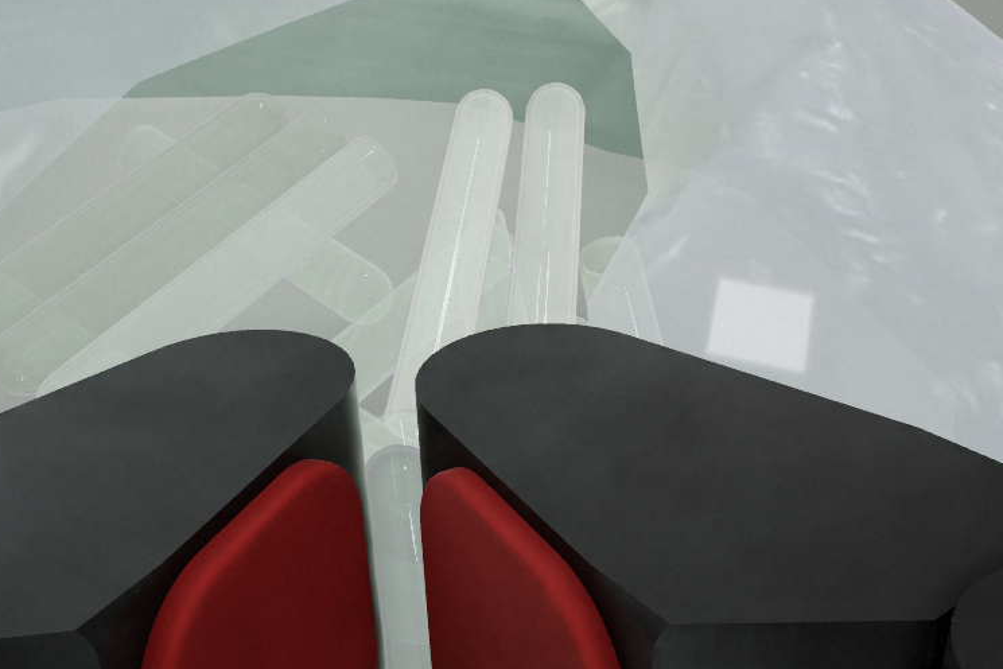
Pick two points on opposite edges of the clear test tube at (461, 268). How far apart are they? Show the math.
Real size ~ 1.1 cm
Edges: (420, 258), (485, 274)
Apparent size = sqrt((485 - 420)**2 + (274 - 258)**2) = 67 px
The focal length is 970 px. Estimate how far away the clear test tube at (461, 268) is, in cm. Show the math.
Distance from the camera = focal length * real size / apparent size = 970 * 1.1 / 67 = 15.9 cm
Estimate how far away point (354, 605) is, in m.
0.094
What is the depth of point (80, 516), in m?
0.076
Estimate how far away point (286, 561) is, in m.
0.081
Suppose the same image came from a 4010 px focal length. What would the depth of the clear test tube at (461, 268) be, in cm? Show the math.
Distance from the camera = focal length * real size / apparent size = 4010 * 1.1 / 67 = 65.8 cm
